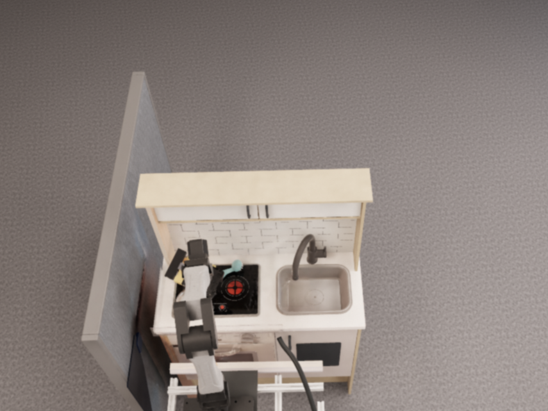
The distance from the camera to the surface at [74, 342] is 2.61 m.
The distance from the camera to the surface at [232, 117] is 3.35 m.
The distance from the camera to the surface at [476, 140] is 3.18 m.
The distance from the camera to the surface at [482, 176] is 3.04 m.
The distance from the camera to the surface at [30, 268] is 2.84 m.
